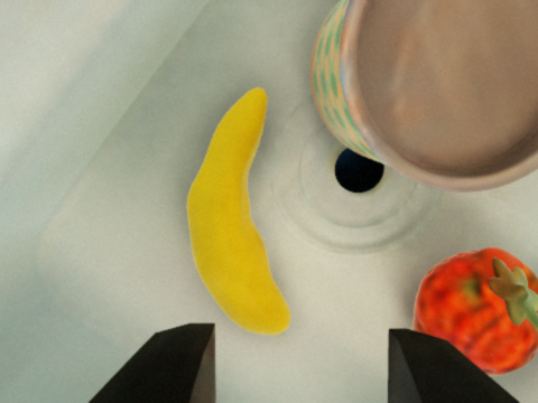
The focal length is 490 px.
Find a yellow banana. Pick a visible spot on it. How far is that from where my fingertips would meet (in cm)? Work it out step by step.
Where the fingertips would meet: pixel (303, 369), depth ≈ 11.5 cm
Yellow banana: pixel (239, 263), depth ≈ 15.0 cm
Ahead = object depth − fingertip depth = 15.0 − 11.5 = 3.5 cm
Right of the fingertips ≈ -1.9 cm
Down from the fingertips ≈ -2.0 cm
Straight-line distance = √(ahead² + right² + down²) = √(3.5² + (-1.9)² + (-2.0)²) = 4.5 cm
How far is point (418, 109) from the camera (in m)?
0.121
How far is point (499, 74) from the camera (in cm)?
12.2
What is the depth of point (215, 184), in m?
0.146
